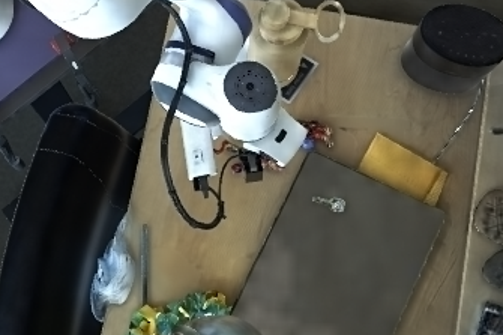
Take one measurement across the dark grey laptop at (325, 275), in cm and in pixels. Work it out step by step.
Physical span: about 25.0 cm
Edge pixels: (261, 245), (403, 312)
Span in the image = sqrt((403 - 261)^2 + (312 - 245)^2) = 157 px
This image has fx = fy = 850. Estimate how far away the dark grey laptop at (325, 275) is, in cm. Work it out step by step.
Distance from the camera = focal length * physical span / span in the image = 850 * 25.0 / 157 = 135.4 cm
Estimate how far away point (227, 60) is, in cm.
116.1
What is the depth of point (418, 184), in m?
1.439
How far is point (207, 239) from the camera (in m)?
1.456
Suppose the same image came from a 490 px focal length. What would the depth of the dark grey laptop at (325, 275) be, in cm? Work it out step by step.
Distance from the camera = focal length * physical span / span in the image = 490 * 25.0 / 157 = 78.0 cm
